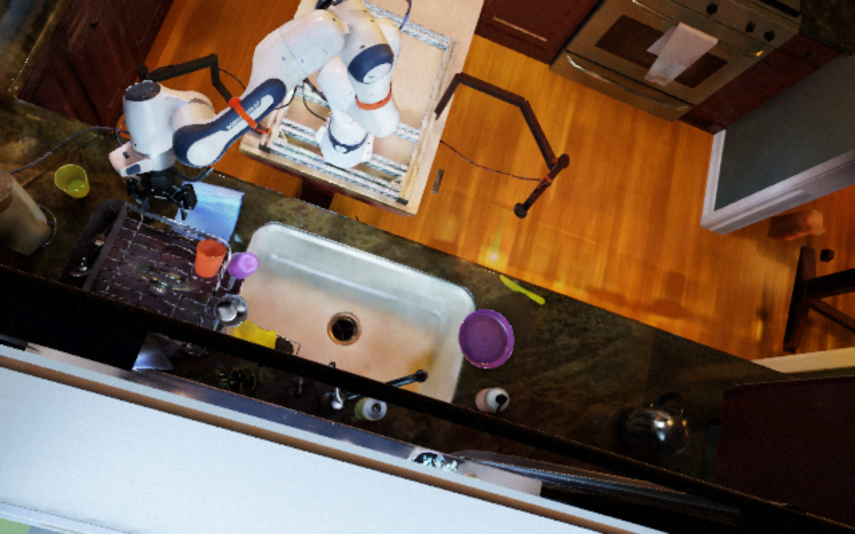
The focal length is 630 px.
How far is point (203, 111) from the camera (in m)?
1.297
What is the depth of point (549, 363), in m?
2.012
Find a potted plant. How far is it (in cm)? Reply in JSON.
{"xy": [241, 381], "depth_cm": 170.6}
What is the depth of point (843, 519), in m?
1.158
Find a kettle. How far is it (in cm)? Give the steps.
Position in the image: (652, 438)
Endpoints: (617, 429), (687, 423)
Size in the image = sqrt((687 - 617)^2 + (429 - 423)^2) = 70 px
True size: about 22.3 cm
Distance from the camera = focal length * true size / size in the image = 630 * 22.3 / 70 = 200.7 cm
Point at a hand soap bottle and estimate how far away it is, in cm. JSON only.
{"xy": [486, 398], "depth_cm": 181.7}
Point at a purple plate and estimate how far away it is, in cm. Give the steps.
Position in the image: (489, 341)
Endpoints: (486, 309), (486, 368)
Size in the image = 368 - 309 = 59 px
True size: about 18.2 cm
Distance from the camera = focal length * true size / size in the image = 630 * 18.2 / 59 = 194.3 cm
